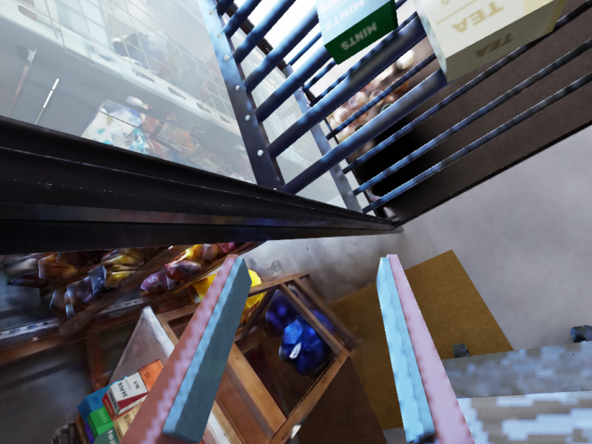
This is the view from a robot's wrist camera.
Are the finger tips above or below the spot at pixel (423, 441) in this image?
Above
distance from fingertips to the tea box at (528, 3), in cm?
17.1 centimetres
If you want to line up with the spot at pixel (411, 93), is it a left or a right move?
Right
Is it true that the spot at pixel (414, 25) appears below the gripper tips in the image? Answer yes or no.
No
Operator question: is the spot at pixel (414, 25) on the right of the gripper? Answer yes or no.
Yes
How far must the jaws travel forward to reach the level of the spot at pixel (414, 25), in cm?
14.4 centimetres
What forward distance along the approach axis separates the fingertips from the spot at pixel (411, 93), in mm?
106 millimetres
